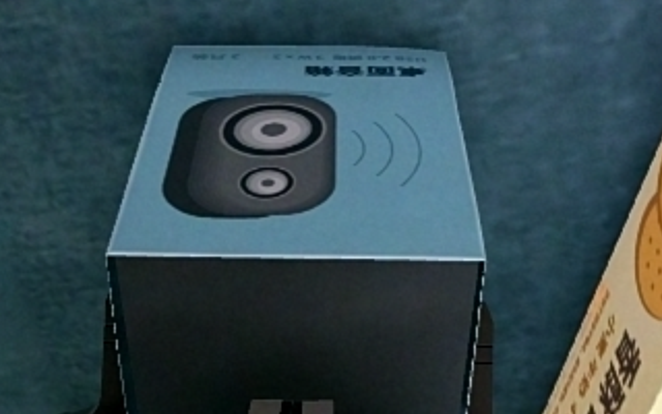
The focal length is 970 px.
Prompt: Which has the lower depth value, the surface at (267, 56) or the surface at (443, 195)? Answer in a sentence.
Response: Weighing the surface at (267, 56) against the surface at (443, 195) for camera distance, the nearer is the surface at (443, 195).

Prompt: What is the depth value of the surface at (439, 141) in centimetres? Answer in a sentence.
Response: From where the picture was taken, the surface at (439, 141) is about 21.0 centimeters away.

Prompt: distance camera the surface at (209, 199)
Measure in centimetres. Answer in a sentence.
Response: Measured from the camera, the surface at (209, 199) is 19.3 centimeters away.

